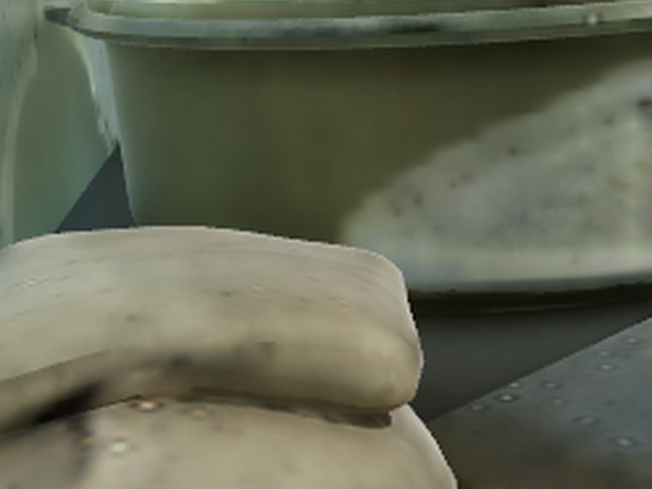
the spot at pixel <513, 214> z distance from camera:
268 mm.
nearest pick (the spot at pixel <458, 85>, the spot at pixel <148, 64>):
The spot at pixel <458, 85>.
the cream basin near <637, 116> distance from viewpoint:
264 mm.
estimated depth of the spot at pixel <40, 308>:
161 mm.
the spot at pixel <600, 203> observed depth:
268 mm.
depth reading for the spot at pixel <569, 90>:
260 mm.
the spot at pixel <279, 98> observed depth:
273 mm.
